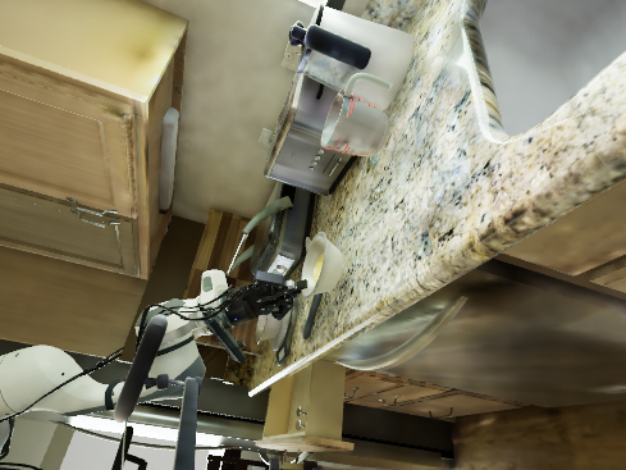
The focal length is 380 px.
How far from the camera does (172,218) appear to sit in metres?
1.612

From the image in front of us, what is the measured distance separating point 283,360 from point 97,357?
0.721 meters

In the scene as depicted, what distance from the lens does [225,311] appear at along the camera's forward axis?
77.5 centimetres

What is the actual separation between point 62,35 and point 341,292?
74.8 centimetres

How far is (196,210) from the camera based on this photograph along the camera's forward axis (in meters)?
1.574

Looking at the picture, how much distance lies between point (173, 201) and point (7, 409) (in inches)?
39.10

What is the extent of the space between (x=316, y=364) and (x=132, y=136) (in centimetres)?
72.0

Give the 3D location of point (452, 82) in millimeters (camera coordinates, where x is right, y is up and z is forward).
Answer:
(209, 228, 571)

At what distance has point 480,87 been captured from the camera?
0.506m

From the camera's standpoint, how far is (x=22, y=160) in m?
0.912

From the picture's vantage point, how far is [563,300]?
548 millimetres

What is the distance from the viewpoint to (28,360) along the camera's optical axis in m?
0.658

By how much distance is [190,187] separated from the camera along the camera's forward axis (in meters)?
1.447

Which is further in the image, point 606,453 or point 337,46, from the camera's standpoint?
point 606,453

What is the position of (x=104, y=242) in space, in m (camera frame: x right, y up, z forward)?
(-0.671, -0.025, 1.224)

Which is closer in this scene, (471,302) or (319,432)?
(471,302)

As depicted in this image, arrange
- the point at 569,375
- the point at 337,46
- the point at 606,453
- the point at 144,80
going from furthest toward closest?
the point at 606,453 > the point at 569,375 > the point at 144,80 > the point at 337,46
